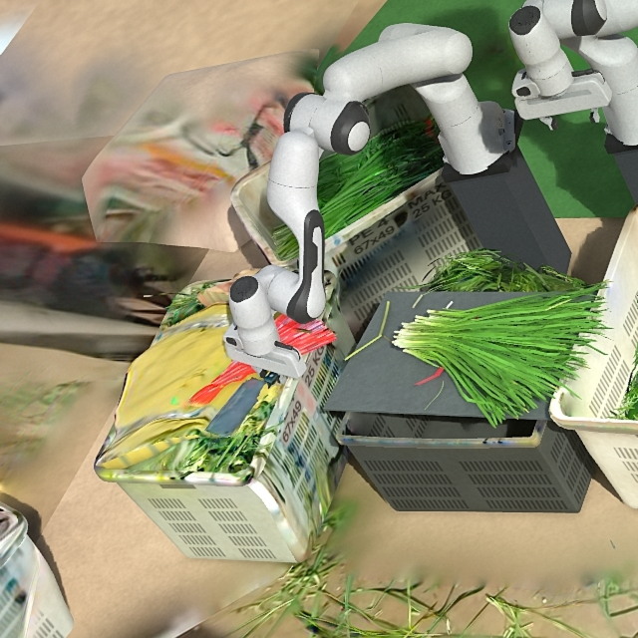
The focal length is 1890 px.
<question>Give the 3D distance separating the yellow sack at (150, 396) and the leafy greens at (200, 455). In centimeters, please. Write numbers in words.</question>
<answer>Twenty-six centimetres</answer>
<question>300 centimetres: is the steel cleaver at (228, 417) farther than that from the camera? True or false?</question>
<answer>True</answer>
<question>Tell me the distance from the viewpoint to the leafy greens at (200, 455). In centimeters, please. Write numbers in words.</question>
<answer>Four hundred thirty-two centimetres</answer>
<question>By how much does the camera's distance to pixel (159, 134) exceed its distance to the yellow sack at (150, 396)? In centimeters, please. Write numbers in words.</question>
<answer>One hundred thirty-seven centimetres</answer>
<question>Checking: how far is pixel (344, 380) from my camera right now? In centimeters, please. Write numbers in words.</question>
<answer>Four hundred thirty-eight centimetres</answer>
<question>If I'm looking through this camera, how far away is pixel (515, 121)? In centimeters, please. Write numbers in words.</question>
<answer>Four hundred fifty-eight centimetres</answer>
